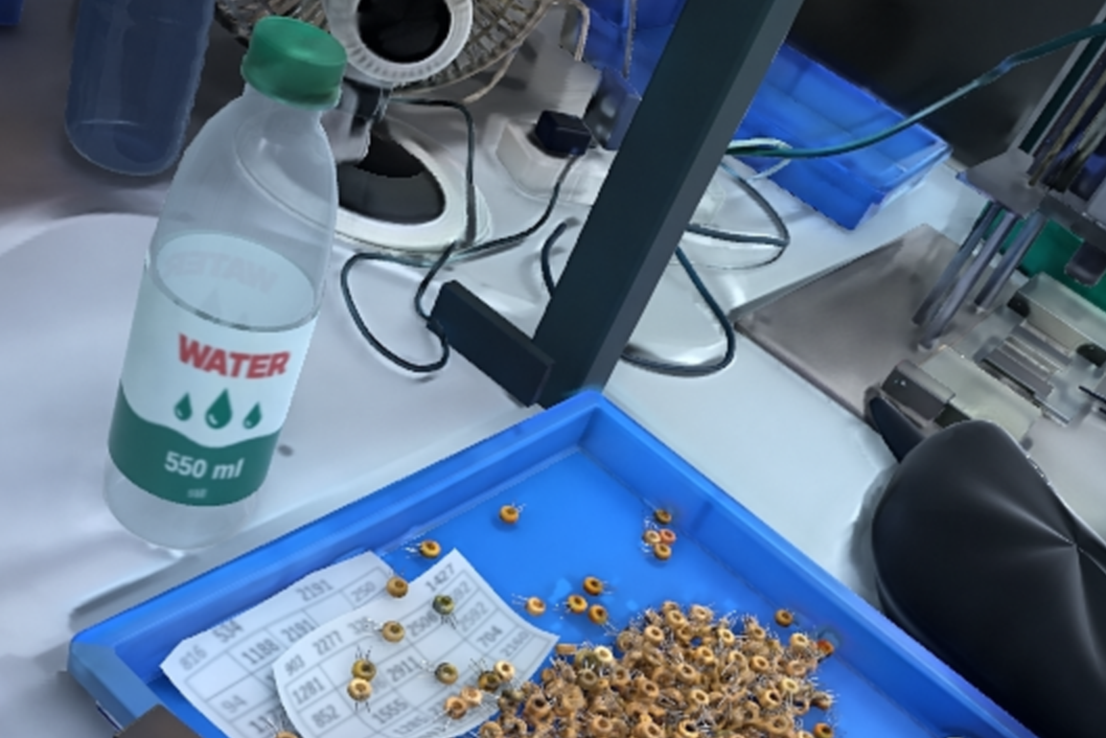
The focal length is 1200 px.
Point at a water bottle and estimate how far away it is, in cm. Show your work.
Pixel: (214, 437)
Edge pixels: (138, 294), (307, 348)
Size in pixels = √((307 - 138)² + (348 - 294)²) = 177 px
Physical size ≈ 6.4 cm
Distance from the camera = focal length × physical size / size in pixels = 1200 × 6.4 / 177 = 43.4 cm
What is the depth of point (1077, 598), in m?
0.641
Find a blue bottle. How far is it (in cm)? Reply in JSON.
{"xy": [130, 103], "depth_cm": 68.4}
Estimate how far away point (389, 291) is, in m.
0.740
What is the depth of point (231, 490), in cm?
49.4
